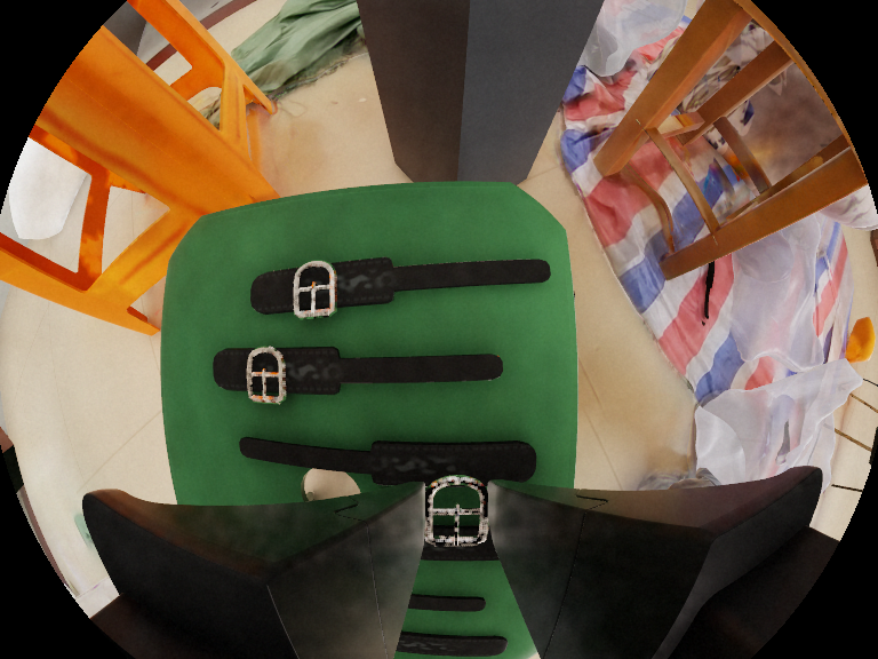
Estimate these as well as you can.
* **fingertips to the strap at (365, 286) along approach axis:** 0.034 metres
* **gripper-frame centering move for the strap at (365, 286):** left by 0.034 metres; up by 0.065 metres
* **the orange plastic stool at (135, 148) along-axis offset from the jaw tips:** 0.054 metres
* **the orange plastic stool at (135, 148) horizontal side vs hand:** left
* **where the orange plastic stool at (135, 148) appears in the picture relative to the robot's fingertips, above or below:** above
